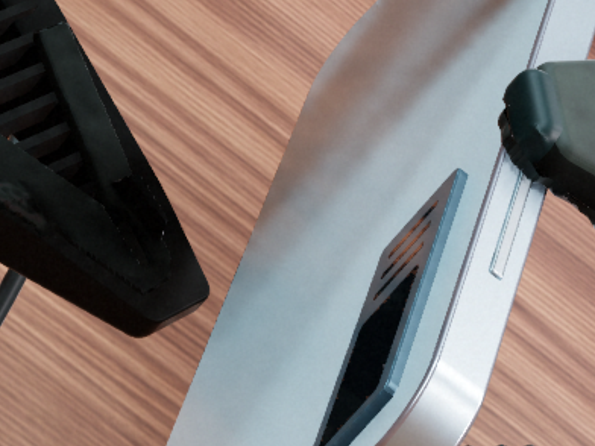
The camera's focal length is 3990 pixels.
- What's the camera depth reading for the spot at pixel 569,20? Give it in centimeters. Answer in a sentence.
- The camera is 46 cm from the spot at pixel 569,20.
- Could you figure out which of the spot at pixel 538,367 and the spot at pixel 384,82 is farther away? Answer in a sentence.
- The spot at pixel 538,367 is further.
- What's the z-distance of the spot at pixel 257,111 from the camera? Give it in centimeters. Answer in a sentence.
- The spot at pixel 257,111 sits about 81 cm away.
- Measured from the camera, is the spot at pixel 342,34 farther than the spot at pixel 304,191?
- yes
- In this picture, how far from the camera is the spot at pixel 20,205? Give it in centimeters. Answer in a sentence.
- That's 53 cm.
